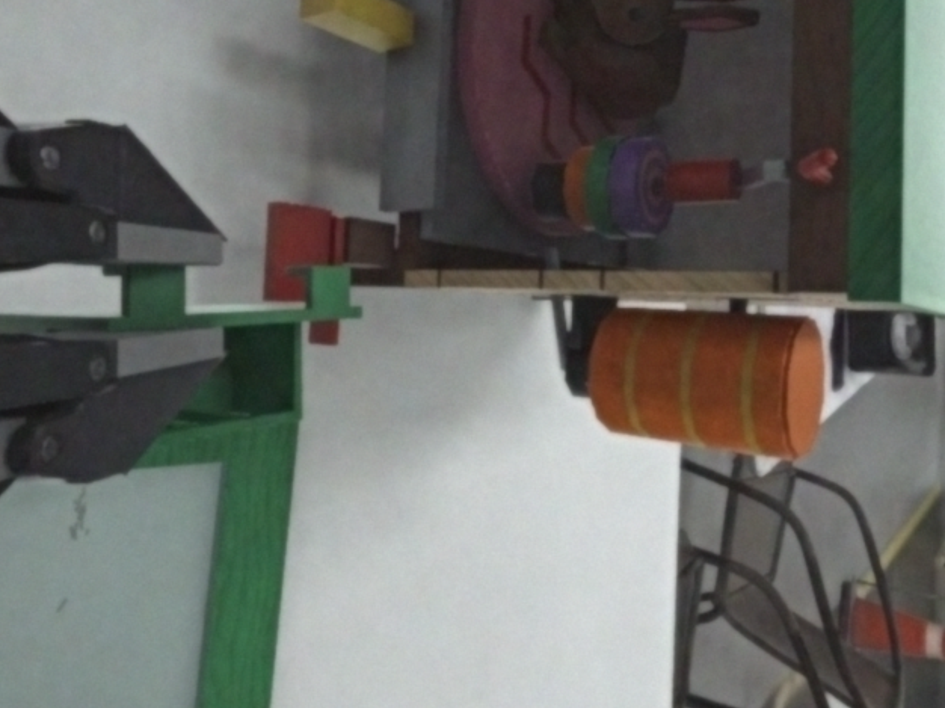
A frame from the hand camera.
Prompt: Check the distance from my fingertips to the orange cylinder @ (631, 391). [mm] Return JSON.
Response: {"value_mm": 153}

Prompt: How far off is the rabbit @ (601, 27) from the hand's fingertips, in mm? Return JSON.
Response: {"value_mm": 207}

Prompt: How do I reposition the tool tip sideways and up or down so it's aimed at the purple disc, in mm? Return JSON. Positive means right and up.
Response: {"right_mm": 105, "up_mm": 40}

